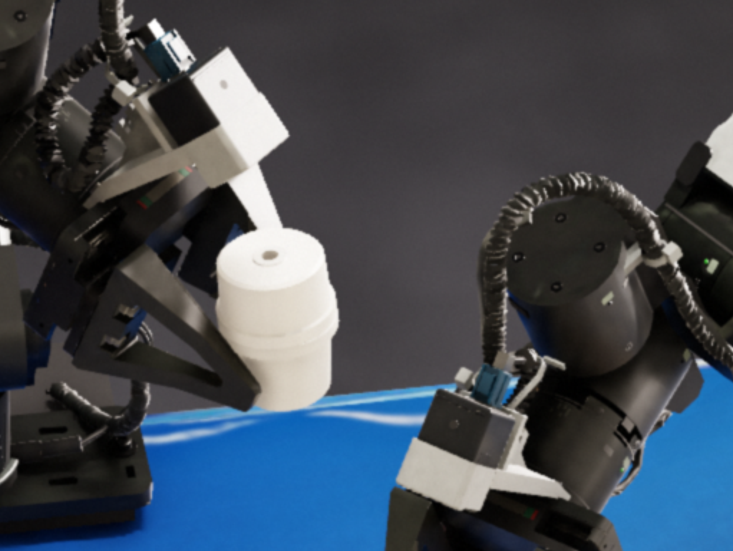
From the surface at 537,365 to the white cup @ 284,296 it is 0.5 ft.
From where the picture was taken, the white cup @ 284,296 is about 5.0 ft away.
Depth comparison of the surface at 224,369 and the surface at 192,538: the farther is the surface at 192,538.
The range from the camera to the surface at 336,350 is 10.4 ft.
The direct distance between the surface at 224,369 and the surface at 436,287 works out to 5.5 ft.
